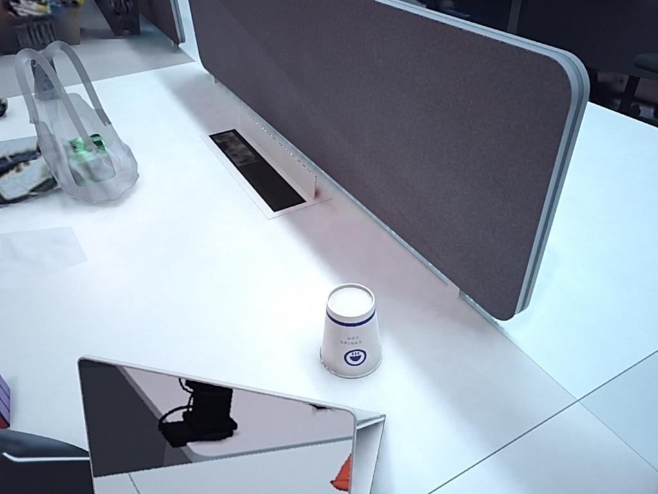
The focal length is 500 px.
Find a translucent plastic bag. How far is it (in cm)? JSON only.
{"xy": [67, 118], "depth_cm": 96.1}
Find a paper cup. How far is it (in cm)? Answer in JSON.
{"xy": [351, 311], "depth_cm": 54.4}
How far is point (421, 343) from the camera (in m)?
0.614
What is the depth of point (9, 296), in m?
0.709
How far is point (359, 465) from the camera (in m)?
0.484
